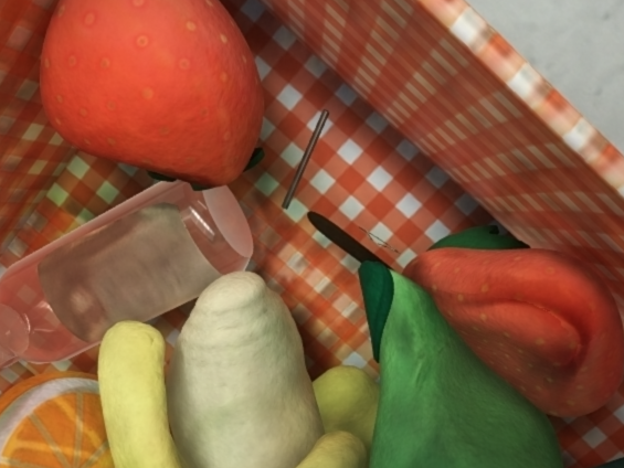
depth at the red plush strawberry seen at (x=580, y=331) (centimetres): 15.0
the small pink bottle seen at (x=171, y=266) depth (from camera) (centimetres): 18.9
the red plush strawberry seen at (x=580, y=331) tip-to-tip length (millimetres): 52
